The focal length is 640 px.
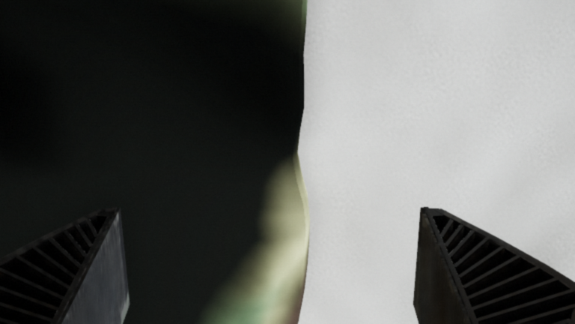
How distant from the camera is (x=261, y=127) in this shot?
0.559ft

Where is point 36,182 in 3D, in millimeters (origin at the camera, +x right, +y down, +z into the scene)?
(-69, 6, 175)

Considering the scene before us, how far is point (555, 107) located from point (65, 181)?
13.8 centimetres

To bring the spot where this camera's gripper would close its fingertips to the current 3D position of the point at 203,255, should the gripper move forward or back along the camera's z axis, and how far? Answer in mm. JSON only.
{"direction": "forward", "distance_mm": 30}

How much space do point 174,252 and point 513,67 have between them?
0.355 ft

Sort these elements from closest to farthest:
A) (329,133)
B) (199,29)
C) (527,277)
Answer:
(527,277)
(199,29)
(329,133)

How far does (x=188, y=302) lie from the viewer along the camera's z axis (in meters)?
0.192

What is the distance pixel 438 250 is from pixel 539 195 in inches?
3.07

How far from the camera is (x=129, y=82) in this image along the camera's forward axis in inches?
6.52

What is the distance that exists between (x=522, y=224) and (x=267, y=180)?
80 millimetres

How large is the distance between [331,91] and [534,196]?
6.9cm

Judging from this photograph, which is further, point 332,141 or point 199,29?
point 332,141

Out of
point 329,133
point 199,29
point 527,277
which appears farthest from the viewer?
point 329,133

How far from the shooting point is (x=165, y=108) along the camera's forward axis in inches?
6.63

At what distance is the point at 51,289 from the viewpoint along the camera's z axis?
119mm

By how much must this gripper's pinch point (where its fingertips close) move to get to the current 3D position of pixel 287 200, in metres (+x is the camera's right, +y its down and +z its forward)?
(0.004, -0.007, 0.023)

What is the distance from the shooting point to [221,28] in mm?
161

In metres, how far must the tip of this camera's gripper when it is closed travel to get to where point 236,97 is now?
0.038

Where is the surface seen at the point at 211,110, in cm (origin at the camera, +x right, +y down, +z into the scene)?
(-2.0, -1.4, 16.9)

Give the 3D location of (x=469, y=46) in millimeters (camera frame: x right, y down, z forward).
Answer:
(49, -31, 172)

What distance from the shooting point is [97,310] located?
12.6cm

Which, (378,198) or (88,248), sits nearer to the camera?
(88,248)

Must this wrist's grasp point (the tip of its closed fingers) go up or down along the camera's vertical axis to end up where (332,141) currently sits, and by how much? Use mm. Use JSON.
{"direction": "up", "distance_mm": 24}

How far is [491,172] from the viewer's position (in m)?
0.188

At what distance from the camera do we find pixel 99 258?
127mm

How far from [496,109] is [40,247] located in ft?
0.404
